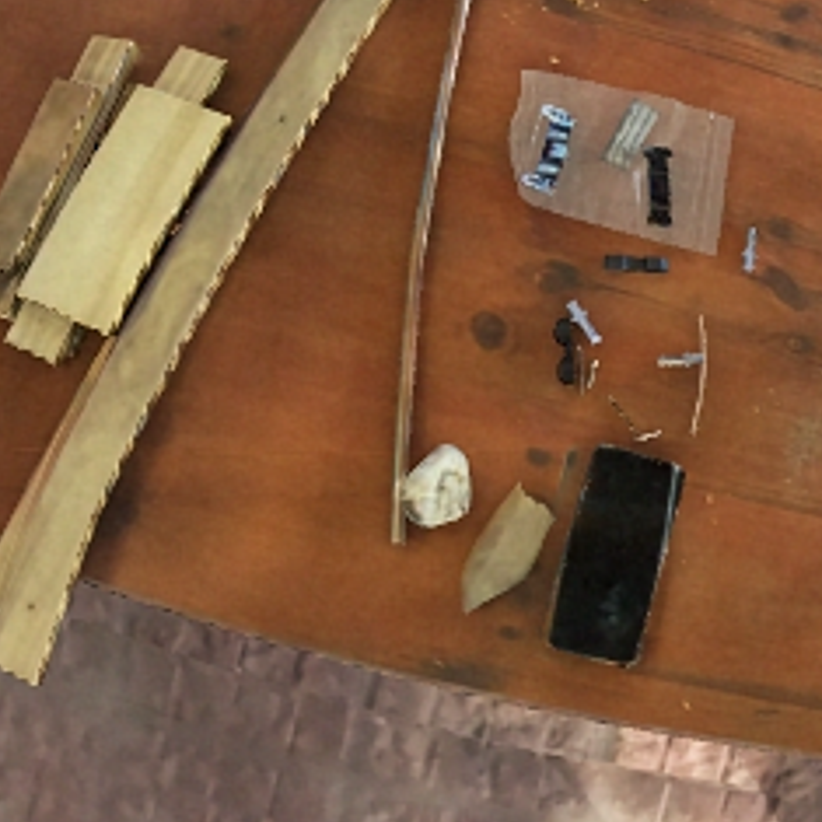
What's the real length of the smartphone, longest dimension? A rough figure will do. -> I'd put the smartphone at 6 inches.
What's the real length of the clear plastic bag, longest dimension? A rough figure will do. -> I'd put the clear plastic bag at 7 inches.
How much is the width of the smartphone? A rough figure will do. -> I'd put it at 3 inches.
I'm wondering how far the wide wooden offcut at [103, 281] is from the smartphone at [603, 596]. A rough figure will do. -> Somewhere around 17 inches.
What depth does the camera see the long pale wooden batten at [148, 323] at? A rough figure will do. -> Roughly 25 inches.
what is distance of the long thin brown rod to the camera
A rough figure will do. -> The camera is 27 inches from the long thin brown rod.
